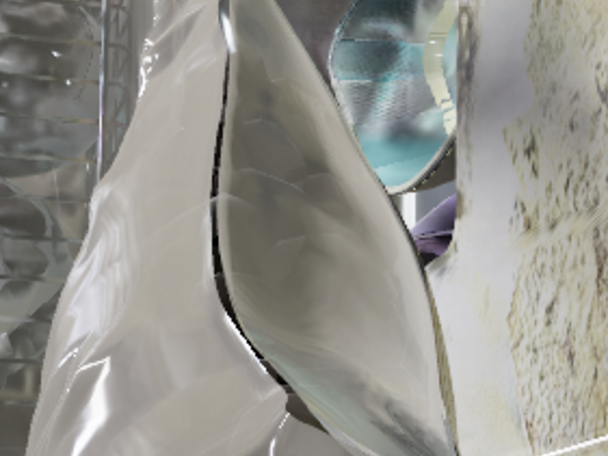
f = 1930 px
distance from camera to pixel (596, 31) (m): 0.492
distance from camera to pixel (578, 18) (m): 0.505
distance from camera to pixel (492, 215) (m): 0.563
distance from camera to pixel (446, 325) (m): 0.598
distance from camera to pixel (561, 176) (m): 0.509
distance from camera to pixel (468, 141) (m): 0.590
